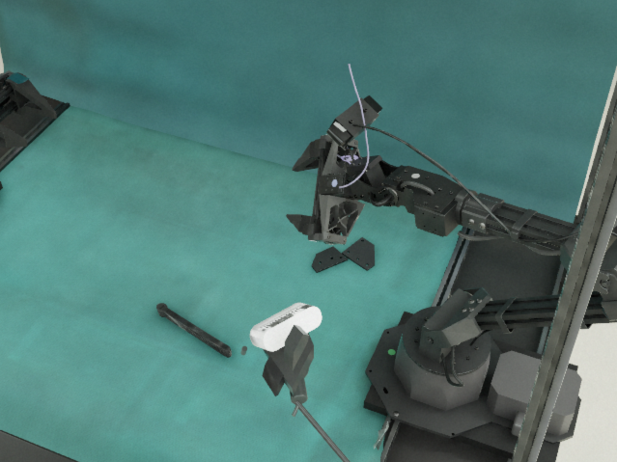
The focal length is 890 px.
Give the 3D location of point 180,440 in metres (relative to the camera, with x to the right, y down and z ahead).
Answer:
(-0.180, 0.293, 1.260)

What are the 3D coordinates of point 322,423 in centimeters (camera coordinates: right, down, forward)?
(2.1, 27.4, 128.1)

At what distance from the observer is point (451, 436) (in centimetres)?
123.1

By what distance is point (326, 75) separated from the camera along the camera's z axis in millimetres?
1553

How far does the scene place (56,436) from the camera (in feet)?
4.140

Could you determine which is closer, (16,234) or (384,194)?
(384,194)

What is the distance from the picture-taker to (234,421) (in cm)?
128.4

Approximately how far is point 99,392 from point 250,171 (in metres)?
0.543

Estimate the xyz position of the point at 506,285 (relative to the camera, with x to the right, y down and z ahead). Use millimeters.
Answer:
(327, 89, 1483)

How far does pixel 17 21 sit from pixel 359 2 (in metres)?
0.733

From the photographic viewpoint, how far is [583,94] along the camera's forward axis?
4.551 feet

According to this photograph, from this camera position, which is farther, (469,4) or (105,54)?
(105,54)

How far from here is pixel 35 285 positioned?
146.5cm

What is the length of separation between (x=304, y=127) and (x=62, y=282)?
514 mm

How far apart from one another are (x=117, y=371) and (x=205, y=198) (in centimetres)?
40.3

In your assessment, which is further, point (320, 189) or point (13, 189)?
point (13, 189)

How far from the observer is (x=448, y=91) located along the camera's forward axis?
4.846 feet

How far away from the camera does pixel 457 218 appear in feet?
3.551

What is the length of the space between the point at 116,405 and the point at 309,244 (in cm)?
43.6

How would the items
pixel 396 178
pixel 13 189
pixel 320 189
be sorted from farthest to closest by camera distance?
pixel 13 189 > pixel 320 189 > pixel 396 178

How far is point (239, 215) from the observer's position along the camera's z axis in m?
1.593

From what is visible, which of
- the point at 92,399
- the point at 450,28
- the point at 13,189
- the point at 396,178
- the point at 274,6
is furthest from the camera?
the point at 13,189

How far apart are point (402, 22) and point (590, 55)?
29.7 cm
